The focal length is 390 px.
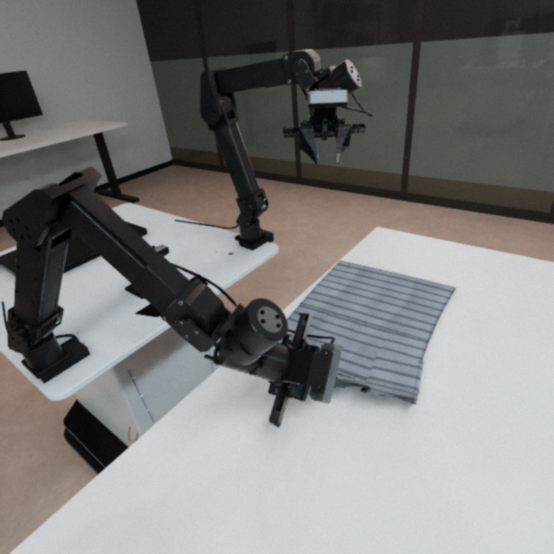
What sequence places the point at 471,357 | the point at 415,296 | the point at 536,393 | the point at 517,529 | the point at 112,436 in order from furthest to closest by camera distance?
1. the point at 112,436
2. the point at 415,296
3. the point at 471,357
4. the point at 536,393
5. the point at 517,529

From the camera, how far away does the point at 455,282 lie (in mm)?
907

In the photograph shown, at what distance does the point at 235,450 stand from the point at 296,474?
0.331 feet

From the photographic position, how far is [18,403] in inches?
67.34

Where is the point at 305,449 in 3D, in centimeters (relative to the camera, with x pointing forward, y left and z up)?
(57.8, -4.3, -25.8)

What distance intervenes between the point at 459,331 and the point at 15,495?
1.545 m

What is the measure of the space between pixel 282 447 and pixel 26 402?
5.291 ft

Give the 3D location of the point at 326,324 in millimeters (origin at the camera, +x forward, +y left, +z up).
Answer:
(812, -104, -99)

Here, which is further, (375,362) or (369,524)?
(375,362)

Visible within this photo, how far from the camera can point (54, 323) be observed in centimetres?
70.9

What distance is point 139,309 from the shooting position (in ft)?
3.024

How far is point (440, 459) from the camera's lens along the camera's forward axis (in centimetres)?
54.7

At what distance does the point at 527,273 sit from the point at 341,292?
443 millimetres

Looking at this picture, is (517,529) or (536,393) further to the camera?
(536,393)

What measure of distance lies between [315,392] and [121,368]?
694 millimetres

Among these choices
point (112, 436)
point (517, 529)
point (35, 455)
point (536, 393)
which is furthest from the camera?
point (35, 455)

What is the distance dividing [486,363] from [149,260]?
1.956ft

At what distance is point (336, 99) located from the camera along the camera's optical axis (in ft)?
2.416

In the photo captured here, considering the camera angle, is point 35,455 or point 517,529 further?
point 35,455

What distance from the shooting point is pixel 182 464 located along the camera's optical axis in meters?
0.575

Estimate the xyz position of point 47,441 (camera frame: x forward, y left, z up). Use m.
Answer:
(1.527, 0.906, -0.650)

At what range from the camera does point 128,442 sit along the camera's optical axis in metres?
1.291

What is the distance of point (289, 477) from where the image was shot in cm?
54.4
